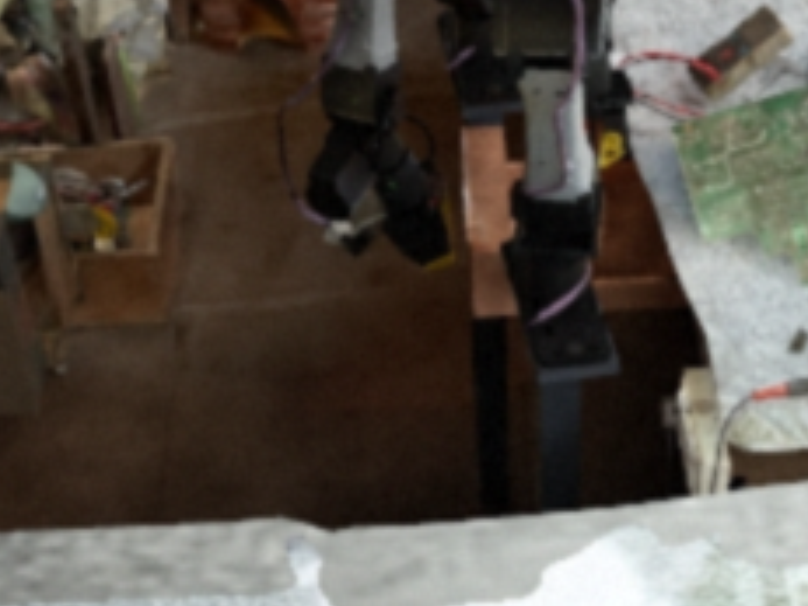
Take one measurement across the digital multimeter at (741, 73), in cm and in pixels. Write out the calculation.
Actual span ≈ 10.9 cm
Endpoints: (710, 98), (791, 35)
Apparent span = √((791 − 710)² + (98 − 35)²) = 103 px
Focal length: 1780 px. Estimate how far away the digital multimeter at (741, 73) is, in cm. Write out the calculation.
Depth = focal length × actual span ÷ apparent span = 1780 × 10.9 ÷ 103 = 188.4 cm
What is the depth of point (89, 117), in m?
3.24
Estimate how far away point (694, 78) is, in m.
2.02
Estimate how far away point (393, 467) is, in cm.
273.5
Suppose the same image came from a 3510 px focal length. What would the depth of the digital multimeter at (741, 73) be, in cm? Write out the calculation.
Depth = focal length × actual span ÷ apparent span = 3510 × 10.9 ÷ 103 = 371.4 cm
